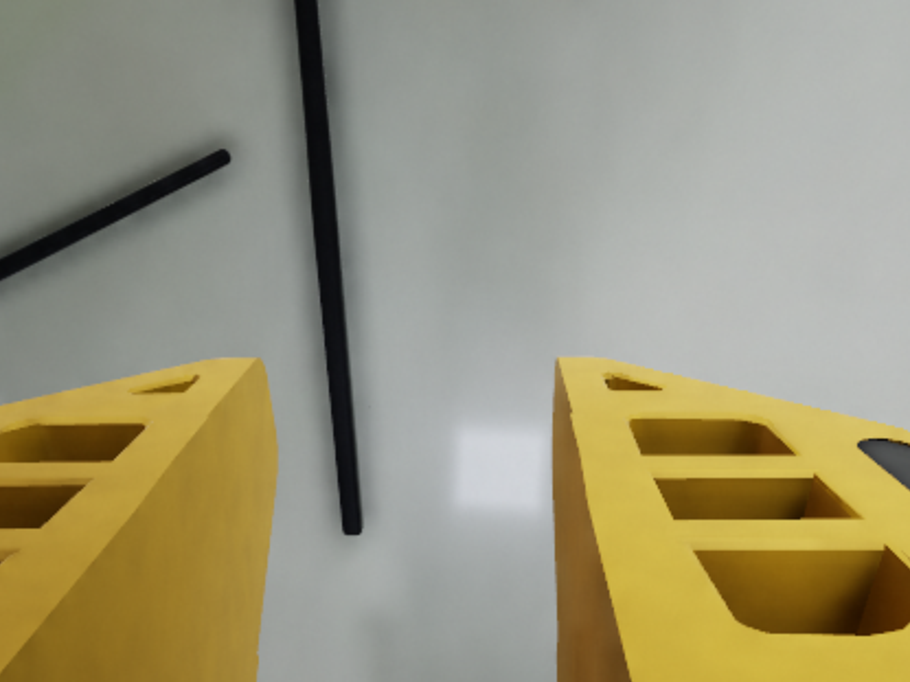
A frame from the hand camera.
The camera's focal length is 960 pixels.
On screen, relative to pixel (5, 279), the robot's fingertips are lower.
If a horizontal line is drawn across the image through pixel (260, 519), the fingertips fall above it.
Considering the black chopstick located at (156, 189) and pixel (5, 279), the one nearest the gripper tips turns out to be the black chopstick located at (156, 189).
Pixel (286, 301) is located 0.187m from the end effector's fingertips.
